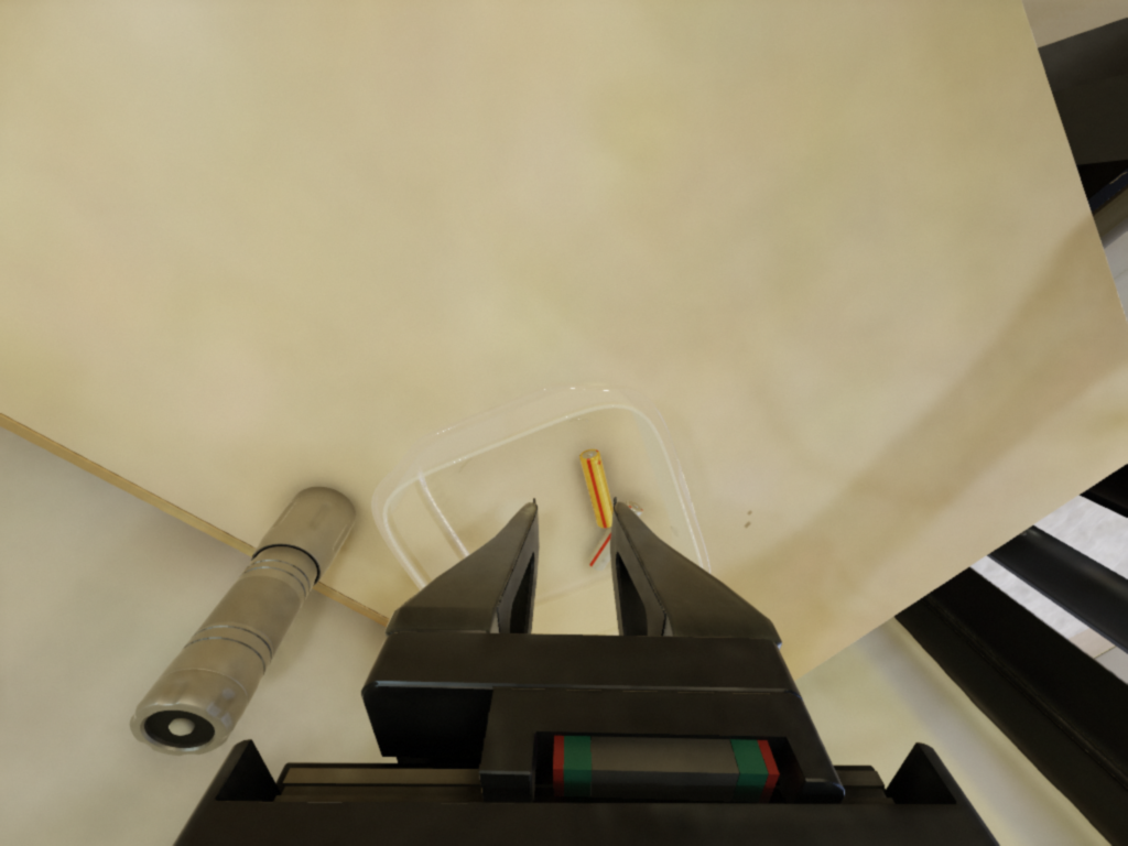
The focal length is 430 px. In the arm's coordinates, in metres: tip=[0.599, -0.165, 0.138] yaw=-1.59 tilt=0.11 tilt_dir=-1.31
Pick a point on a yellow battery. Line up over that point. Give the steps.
Yellow battery: at (600, 491)
Where the gripper would land: (557, 433)
Error right in the image ≈ 0.021 m
Error up in the image ≈ -0.029 m
Image right, in the arm's axes = (cos(yaw), sin(yaw)) = (cos(-1.59), sin(-1.59)) = (-0.019, -1.000)
Image up, in the arm's axes = (-sin(yaw), cos(yaw)) = (1.000, -0.019)
Move = error right × image right + error up × image up = 0.021 × (-0.019, -1.000) + (-0.029) × (1.000, -0.019) = (-0.029, -0.020) m
Target = tip + move = (0.599, -0.165) + (-0.029, -0.020) = (0.570, -0.185) m
Distance to move = √((-0.029)² + (-0.020)²) = 0.035 m
Already lined up (within 0.02 m)? 0.035 ≥ 0.02, so no
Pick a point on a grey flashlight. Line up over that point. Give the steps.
Grey flashlight: at (289, 561)
Where the gripper would land: (557, 433)
Error right in the image ≈ -0.112 m
Error up in the image ≈ -0.029 m
Image right, in the arm's axes = (cos(yaw), sin(yaw)) = (cos(-1.59), sin(-1.59)) = (-0.019, -1.000)
Image up, in the arm's axes = (-sin(yaw), cos(yaw)) = (1.000, -0.019)
Move = error right × image right + error up × image up = -0.112 × (-0.019, -1.000) + (-0.029) × (1.000, -0.019) = (-0.027, 0.113) m
Target = tip + move = (0.599, -0.165) + (-0.027, 0.113) = (0.572, -0.052) m
Distance to move = √((-0.027)² + 0.113²) = 0.116 m
Already lined up (within 0.02 m)? 0.116 ≥ 0.02, so no
